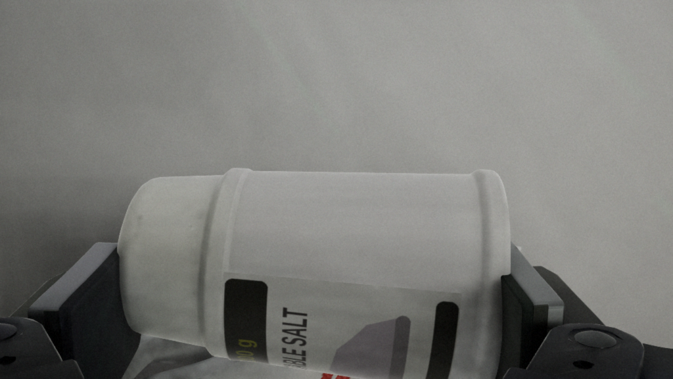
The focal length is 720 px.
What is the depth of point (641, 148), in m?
0.269
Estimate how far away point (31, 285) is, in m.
0.248
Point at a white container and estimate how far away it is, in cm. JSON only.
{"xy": [188, 241], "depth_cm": 12.7}
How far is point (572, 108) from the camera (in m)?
0.261
